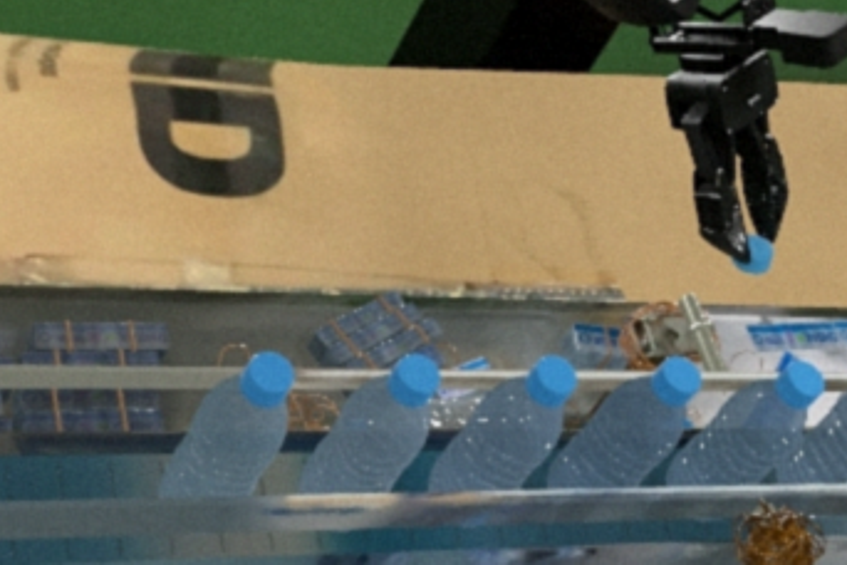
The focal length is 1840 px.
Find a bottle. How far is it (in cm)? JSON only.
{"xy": [736, 444], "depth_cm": 143.5}
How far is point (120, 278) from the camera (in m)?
1.70
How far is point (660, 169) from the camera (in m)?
2.06
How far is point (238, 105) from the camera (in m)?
1.89
